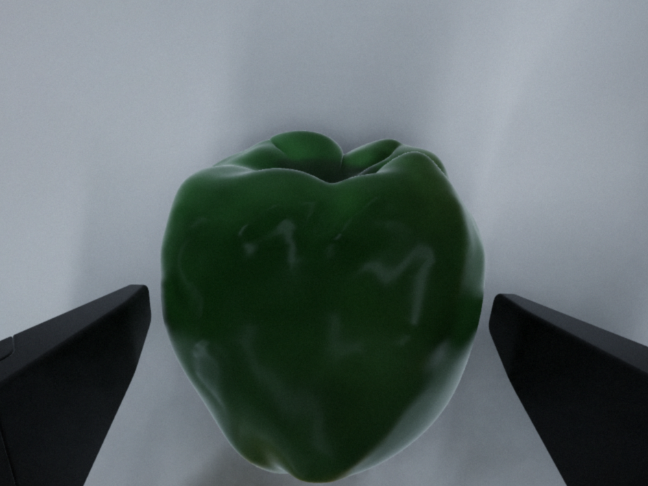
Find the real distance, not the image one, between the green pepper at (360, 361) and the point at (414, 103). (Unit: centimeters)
9.2
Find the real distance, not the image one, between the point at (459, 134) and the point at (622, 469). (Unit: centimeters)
9.8
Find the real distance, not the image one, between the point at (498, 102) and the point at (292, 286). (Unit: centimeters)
9.8
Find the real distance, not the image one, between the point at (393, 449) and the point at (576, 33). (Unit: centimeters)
12.6
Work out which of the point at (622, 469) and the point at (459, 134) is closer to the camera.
point at (622, 469)
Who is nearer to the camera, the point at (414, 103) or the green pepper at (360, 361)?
green pepper at (360, 361)
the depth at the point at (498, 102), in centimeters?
14.0
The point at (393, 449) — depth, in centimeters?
10.0
